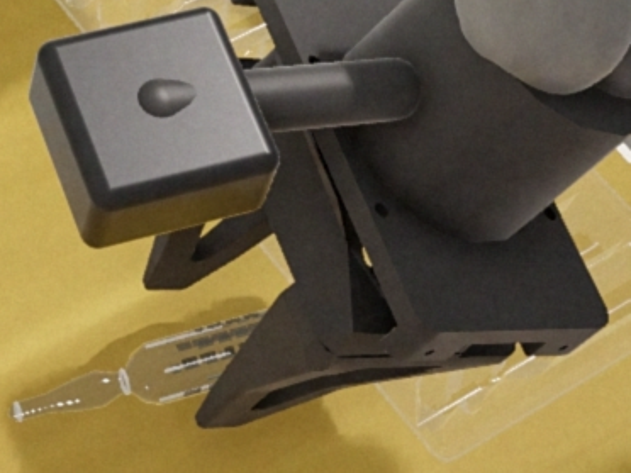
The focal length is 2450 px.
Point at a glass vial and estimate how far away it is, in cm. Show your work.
Pixel: (190, 360)
Edge pixels: (134, 351), (149, 403)
Size in pixels = √((149 − 134)² + (403 − 351)²) = 54 px
Real size ≈ 1.4 cm
Depth = focal length × real size / size in pixels = 2450 × 1.4 / 54 = 63.5 cm
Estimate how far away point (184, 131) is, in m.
0.507
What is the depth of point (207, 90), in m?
0.514
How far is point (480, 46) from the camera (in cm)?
52.8
